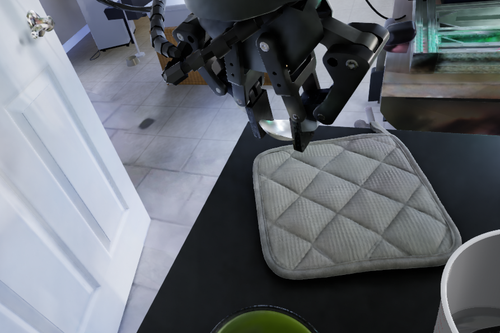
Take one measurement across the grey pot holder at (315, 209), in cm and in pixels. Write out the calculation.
Actual span: about 20.9 cm
Edges: (256, 212), (433, 190)
Span in the image = sqrt((433 - 256)^2 + (212 - 190)^2) = 178 px
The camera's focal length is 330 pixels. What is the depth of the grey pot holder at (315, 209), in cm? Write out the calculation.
Depth = focal length * actual span / span in the image = 330 * 20.9 / 178 = 38.7 cm
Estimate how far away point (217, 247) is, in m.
0.41
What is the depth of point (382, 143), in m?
0.46
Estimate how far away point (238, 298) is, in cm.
35.8
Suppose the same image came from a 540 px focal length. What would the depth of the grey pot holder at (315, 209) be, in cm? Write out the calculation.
Depth = focal length * actual span / span in the image = 540 * 20.9 / 178 = 63.4 cm
